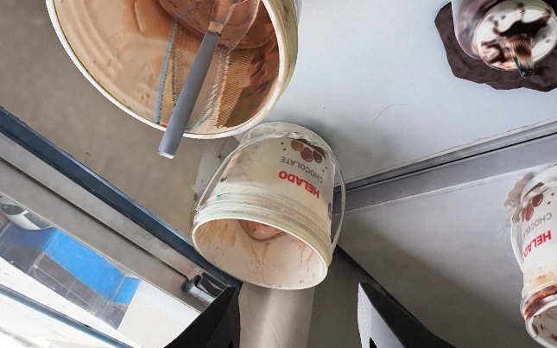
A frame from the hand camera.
The window latch lever at pixel (208, 282) is how far from the camera? Around 55.7 centimetres
Taking depth into account, what's the distance between the window latch lever at pixel (208, 282) and the white ice cream tub at pixel (288, 205)? Around 18.5 centimetres
Camera-to-white ice cream tub at pixel (288, 205) range? Around 47.7 centimetres
Measure the straight-line distance from the spot at (368, 117) to the spot at (230, 107). Around 24.1 centimetres
If I'm looking through this camera, how far away is the spot at (143, 115)? Around 36.1 centimetres
